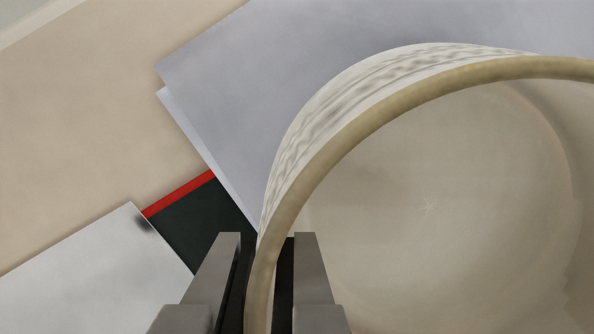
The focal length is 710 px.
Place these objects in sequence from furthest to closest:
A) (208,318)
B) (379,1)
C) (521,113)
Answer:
1. (379,1)
2. (521,113)
3. (208,318)

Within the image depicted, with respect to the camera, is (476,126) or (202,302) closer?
(202,302)

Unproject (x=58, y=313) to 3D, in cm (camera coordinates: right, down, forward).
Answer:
(-7.7, 4.7, 22.8)

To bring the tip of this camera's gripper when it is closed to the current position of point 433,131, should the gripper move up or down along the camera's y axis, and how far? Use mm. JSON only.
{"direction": "up", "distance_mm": 29}

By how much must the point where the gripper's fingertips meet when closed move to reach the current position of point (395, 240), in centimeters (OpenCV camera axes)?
(3.2, 0.0, 4.9)

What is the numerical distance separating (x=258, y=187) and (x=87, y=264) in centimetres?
6.0

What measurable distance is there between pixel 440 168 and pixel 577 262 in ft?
0.14

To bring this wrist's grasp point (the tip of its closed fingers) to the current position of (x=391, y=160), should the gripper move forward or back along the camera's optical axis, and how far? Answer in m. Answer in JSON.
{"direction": "forward", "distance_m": 0.044}

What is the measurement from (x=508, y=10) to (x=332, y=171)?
7.7 cm

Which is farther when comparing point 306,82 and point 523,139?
point 306,82

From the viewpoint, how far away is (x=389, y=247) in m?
0.19

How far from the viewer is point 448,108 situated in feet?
0.59

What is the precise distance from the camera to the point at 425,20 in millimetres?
211

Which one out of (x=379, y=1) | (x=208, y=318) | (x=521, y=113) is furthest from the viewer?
(x=379, y=1)

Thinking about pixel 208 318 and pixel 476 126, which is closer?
pixel 208 318

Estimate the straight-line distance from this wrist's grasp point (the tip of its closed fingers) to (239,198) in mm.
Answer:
84

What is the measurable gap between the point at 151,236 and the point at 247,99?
5.3cm

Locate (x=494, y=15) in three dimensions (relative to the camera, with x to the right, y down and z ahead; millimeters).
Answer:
(59, -45, 211)

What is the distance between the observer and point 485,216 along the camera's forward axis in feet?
0.61

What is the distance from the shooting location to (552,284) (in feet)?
0.61

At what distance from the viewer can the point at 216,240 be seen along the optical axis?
0.438 ft

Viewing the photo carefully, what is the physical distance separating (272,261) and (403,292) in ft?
0.30

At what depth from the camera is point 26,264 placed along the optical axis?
0.735ft

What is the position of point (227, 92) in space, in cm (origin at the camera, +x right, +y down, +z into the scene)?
(-2.1, -2.2, 21.4)

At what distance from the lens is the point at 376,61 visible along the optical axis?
15.5cm

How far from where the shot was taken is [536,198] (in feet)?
0.61

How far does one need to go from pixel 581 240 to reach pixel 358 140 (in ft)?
0.34
